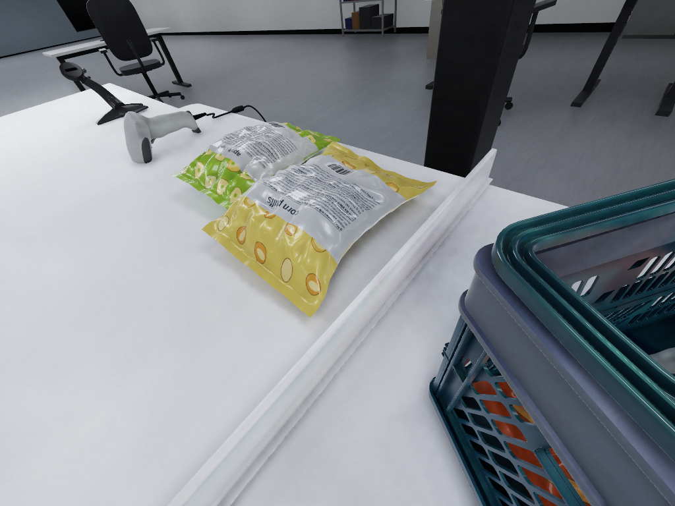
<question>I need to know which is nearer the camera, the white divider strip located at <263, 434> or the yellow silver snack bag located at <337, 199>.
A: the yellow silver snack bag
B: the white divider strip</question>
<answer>B</answer>
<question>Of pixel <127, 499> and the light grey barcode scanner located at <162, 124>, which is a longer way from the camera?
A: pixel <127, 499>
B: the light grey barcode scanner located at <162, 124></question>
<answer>B</answer>
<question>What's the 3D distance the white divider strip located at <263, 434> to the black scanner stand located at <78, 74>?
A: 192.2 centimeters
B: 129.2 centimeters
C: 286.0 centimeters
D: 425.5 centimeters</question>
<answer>B</answer>
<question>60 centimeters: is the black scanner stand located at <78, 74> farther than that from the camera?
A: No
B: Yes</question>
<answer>B</answer>
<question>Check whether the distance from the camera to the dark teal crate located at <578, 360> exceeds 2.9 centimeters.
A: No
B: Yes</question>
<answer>B</answer>
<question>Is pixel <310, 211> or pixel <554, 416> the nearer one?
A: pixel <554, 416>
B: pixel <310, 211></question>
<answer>A</answer>
